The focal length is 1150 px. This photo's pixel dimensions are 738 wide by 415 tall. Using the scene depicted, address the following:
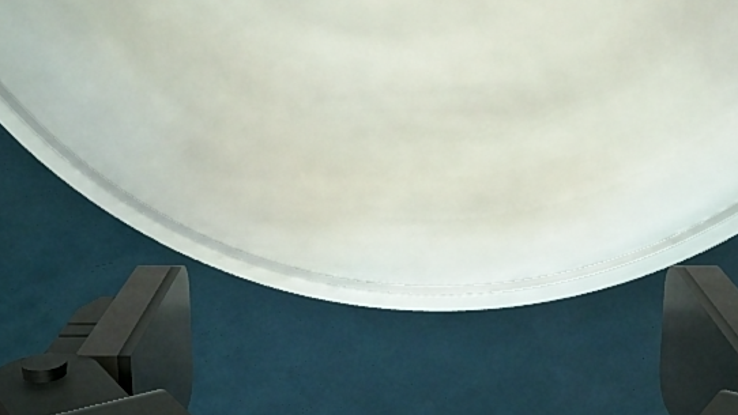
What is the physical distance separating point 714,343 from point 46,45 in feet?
0.44

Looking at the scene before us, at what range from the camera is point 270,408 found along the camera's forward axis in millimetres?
284

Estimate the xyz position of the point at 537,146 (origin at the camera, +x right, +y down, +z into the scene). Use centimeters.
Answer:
(3.3, -1.2, 22.6)

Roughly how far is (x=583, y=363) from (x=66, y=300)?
12.2cm

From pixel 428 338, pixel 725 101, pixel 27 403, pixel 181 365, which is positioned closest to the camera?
pixel 27 403

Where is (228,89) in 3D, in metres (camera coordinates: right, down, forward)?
(-0.028, -0.023, 0.227)

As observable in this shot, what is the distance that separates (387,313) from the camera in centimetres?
26.6

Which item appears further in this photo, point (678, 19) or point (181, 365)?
point (678, 19)

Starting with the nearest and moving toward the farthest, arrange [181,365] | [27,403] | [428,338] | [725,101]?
1. [27,403]
2. [181,365]
3. [725,101]
4. [428,338]

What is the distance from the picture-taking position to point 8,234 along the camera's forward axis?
263 millimetres

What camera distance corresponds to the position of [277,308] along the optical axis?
0.27 metres

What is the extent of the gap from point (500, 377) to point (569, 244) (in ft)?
0.18

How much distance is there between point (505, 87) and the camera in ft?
0.74

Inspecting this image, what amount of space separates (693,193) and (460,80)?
0.164 ft

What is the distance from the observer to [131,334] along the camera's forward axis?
0.14 m

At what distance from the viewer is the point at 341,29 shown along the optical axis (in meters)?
0.22

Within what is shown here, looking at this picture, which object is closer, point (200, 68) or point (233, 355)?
point (200, 68)

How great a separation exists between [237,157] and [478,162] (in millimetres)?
48

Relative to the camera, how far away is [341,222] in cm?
23.1

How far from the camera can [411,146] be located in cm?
23.0

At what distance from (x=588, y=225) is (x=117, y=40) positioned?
98 mm

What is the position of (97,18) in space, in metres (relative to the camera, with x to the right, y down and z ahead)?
(-0.051, -0.035, 0.217)

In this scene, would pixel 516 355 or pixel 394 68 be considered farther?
pixel 516 355
